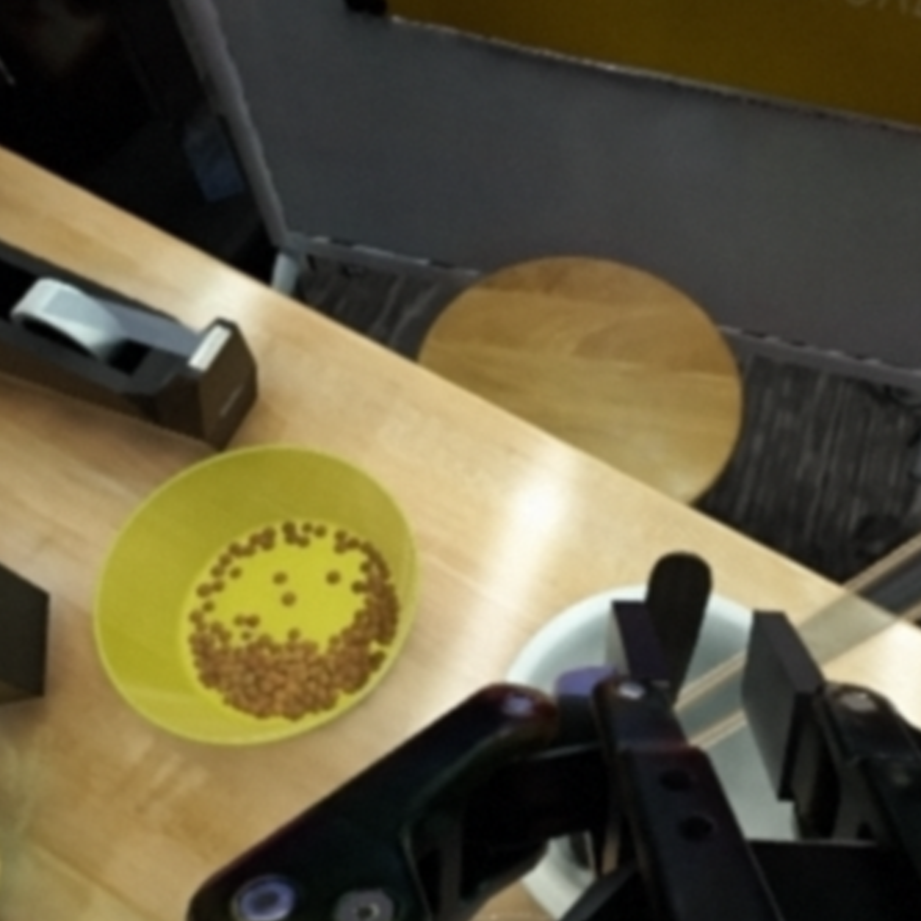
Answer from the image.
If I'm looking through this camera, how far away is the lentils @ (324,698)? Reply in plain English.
It's about 32.2 cm away.

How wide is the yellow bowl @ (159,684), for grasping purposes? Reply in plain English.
It's about 11.9 cm across.

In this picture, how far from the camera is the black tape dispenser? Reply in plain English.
It's roughly 33.4 cm from the lens.

